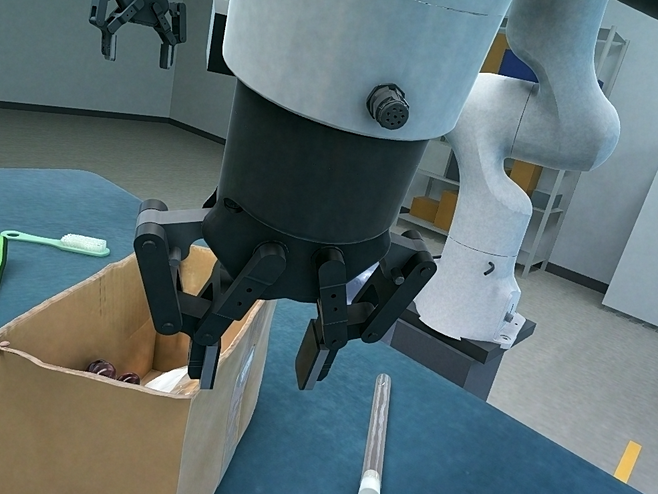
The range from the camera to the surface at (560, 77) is 25.8 inches.
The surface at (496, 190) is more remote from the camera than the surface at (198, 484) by 14.8 inches.
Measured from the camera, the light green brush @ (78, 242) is 32.4 inches away.
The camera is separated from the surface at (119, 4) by 30.8 inches.
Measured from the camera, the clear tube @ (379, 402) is 22.9 inches away.
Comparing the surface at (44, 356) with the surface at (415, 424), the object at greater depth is the surface at (415, 424).
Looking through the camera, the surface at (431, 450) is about 21.8 inches away.
